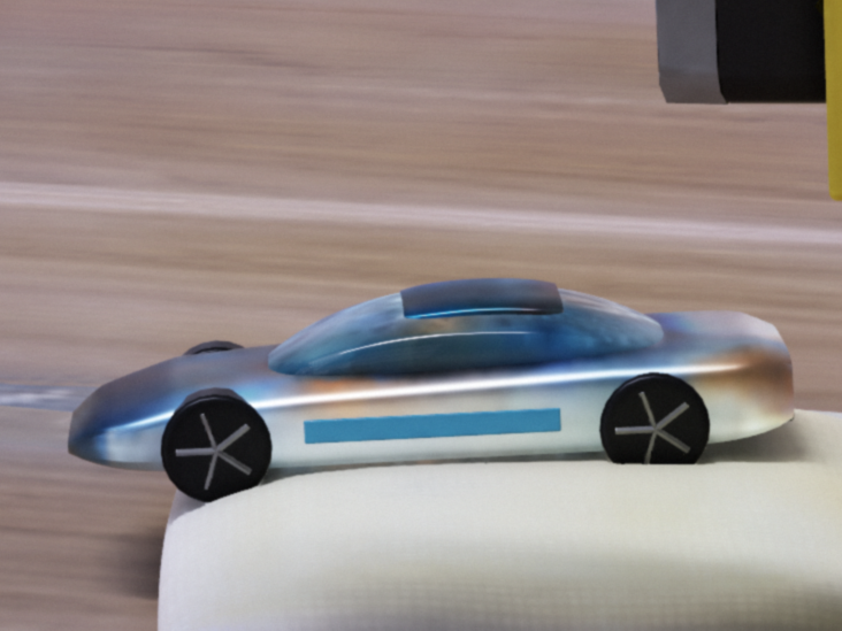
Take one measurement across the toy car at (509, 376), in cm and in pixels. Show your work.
True size ~ 7.6 cm
Endpoints: (72, 412), (790, 354)
Size in pixels = sqrt((790 - 72)**2 + (412 - 354)**2) = 720 px
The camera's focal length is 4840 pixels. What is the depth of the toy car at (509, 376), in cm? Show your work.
Distance = focal length * true size / size in pixels = 4840 * 7.6 / 720 = 51.1 cm
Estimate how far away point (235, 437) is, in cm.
50.1
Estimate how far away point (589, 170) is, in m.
0.690
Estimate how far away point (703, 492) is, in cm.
49.3
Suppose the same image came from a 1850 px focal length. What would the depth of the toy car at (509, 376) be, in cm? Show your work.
Distance = focal length * true size / size in pixels = 1850 * 7.6 / 720 = 19.5 cm
